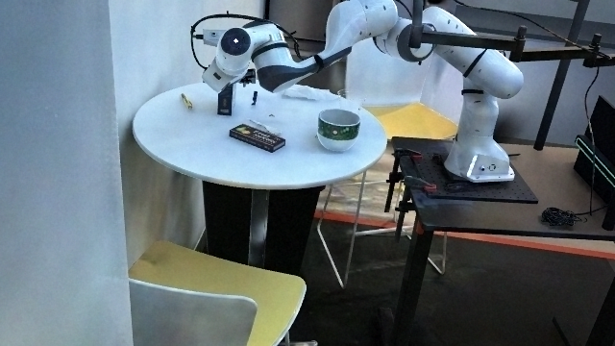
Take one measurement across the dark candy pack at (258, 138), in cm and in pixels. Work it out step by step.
Physical span: about 15.8 cm
Edge pixels: (232, 128), (281, 147)
Apparent span = sqrt((281 - 232)^2 + (147 - 128)^2) = 53 px
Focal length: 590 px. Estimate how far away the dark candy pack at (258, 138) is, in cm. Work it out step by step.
Depth = focal length * physical span / apparent span = 590 * 15.8 / 53 = 175.9 cm
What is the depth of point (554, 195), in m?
1.916
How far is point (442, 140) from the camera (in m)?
2.217
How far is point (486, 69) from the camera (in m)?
1.683
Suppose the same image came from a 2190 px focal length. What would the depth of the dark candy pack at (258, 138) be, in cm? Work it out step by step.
Depth = focal length * physical span / apparent span = 2190 * 15.8 / 53 = 652.9 cm
